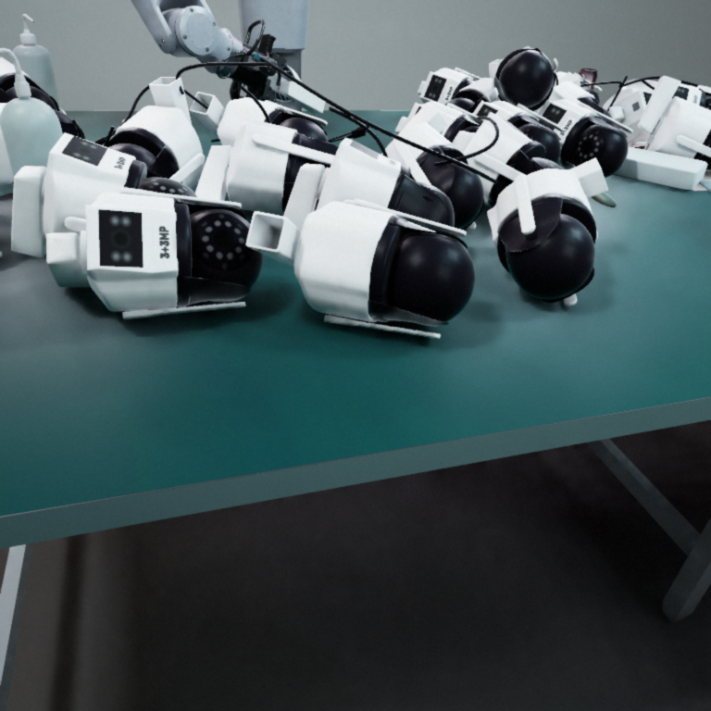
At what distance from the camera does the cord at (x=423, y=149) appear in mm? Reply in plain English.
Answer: Somewhere near 696 mm.
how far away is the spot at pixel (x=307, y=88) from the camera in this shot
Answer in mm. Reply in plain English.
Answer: Roughly 741 mm.
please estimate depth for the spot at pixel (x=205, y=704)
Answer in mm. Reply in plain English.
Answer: The spot at pixel (x=205, y=704) sits about 1025 mm away.
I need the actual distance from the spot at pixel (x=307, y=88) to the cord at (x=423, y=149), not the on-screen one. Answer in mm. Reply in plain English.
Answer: Roughly 172 mm.
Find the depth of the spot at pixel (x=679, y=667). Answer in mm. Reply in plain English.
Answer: About 1131 mm.
